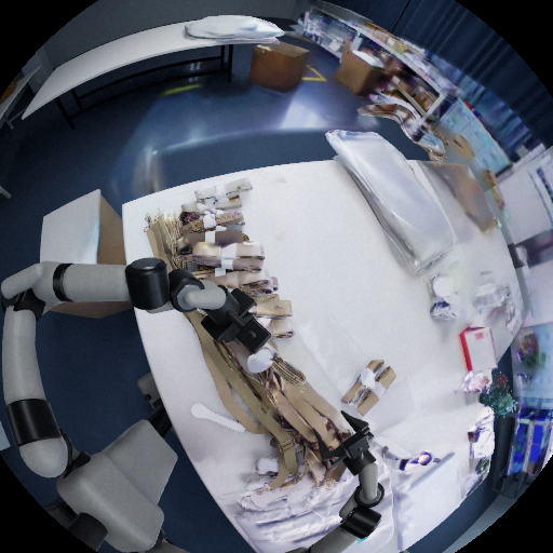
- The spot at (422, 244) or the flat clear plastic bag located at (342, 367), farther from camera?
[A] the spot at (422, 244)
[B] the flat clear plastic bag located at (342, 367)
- [A] the spot at (422, 244)
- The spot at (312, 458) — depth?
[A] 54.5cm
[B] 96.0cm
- [A] 54.5cm
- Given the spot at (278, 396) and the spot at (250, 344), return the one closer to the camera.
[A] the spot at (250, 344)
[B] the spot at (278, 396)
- [A] the spot at (250, 344)
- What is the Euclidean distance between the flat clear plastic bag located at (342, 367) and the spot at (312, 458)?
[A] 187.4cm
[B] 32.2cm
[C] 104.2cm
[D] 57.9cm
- [B] 32.2cm
